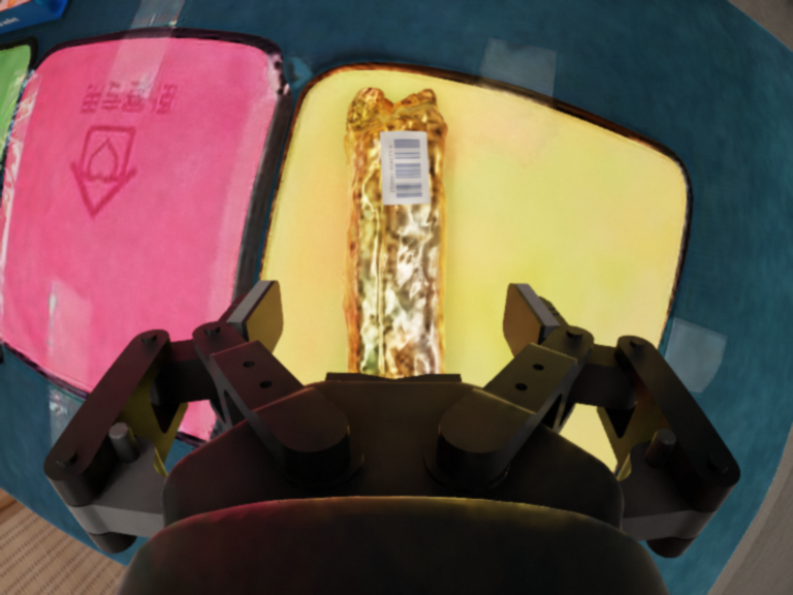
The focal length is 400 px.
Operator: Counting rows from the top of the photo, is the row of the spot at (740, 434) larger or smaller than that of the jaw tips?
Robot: Larger.
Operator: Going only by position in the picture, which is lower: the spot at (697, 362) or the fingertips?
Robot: The spot at (697, 362).
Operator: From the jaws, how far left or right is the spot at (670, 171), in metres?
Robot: 0.209 metres right.
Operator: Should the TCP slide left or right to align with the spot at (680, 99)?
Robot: Right.
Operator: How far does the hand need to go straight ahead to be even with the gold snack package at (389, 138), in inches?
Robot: 2.9 inches.
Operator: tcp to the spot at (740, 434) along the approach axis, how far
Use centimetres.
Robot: 5.2 centimetres.
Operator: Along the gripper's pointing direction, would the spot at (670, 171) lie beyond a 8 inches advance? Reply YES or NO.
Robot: NO.
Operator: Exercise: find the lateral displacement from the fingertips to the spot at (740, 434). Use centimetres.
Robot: 33.2 centimetres right.
